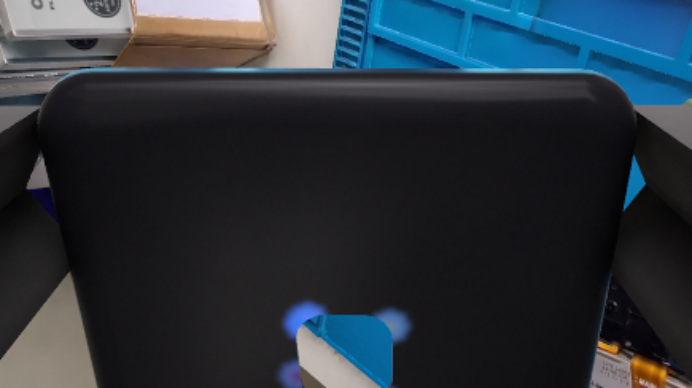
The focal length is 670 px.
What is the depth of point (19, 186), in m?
0.084
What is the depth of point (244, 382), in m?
0.094
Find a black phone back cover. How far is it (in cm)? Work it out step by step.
Location: (223, 213)
Opposite edges: (79, 310), (604, 310)
Span in the image = 604 − 79 = 525 px
Actual span ≈ 6.9 cm
Depth = focal length × actual span / span in the image = 670 × 6.9 / 525 = 8.8 cm
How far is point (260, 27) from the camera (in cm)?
47.7
